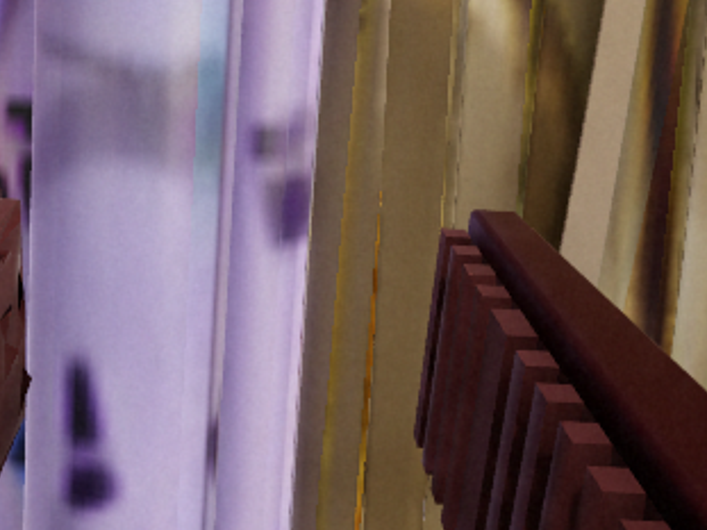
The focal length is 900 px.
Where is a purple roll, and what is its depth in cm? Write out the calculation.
Location: (160, 337)
Opposite edges: (29, 211), (231, 215)
Span in pixels = √((231 − 29)² + (215 − 211)²) = 202 px
True span ≈ 2.7 cm
Depth = focal length × true span ÷ span in pixels = 900 × 2.7 ÷ 202 = 12.0 cm
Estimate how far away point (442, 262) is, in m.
0.074
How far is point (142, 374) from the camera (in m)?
0.115
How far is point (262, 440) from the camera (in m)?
0.145
